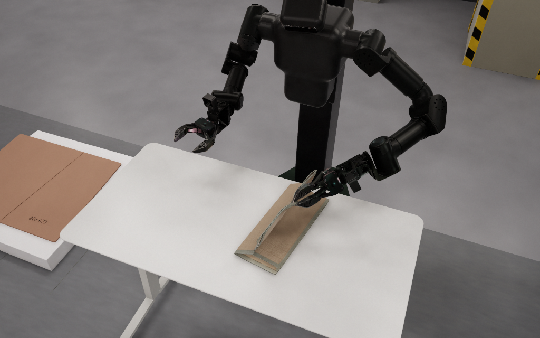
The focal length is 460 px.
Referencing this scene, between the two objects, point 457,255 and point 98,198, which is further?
point 457,255

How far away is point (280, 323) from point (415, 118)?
121.1 centimetres

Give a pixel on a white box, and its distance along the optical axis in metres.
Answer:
(46,259), 2.406 metres

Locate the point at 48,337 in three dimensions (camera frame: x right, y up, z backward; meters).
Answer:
(-1.043, -0.794, -2.186)

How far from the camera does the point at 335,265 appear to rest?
155.4 cm

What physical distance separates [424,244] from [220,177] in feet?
4.53

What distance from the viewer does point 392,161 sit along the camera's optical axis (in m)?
1.56

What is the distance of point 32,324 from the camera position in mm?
2237

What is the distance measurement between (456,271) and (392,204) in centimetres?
55.6

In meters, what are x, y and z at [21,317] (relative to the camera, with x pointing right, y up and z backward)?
(-1.211, -0.722, -2.263)

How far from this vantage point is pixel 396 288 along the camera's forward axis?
1488 millimetres

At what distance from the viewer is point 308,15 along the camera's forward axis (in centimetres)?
152.2

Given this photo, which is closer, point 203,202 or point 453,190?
point 203,202

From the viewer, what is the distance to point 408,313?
2311 millimetres

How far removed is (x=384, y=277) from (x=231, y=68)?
3.520 feet

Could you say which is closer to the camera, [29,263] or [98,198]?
[98,198]

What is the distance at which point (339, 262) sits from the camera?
1562mm

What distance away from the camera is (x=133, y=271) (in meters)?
2.47
